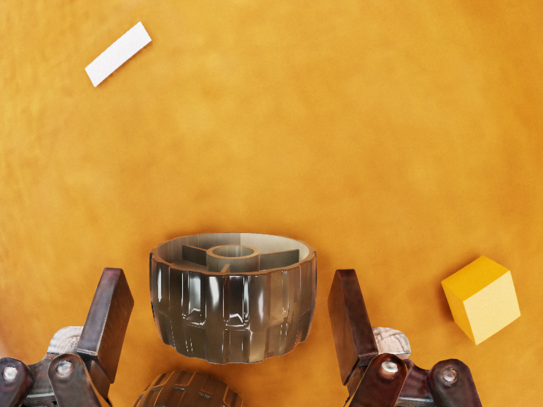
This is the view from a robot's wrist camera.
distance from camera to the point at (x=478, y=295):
12.3 cm
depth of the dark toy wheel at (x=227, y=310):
9.5 cm
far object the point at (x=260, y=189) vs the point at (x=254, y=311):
the point at (x=260, y=189)
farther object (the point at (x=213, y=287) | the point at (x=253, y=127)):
the point at (x=253, y=127)
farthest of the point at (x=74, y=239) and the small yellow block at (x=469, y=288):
the point at (x=74, y=239)
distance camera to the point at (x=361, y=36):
13.7 cm
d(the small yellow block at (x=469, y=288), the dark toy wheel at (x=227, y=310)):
10.3 cm
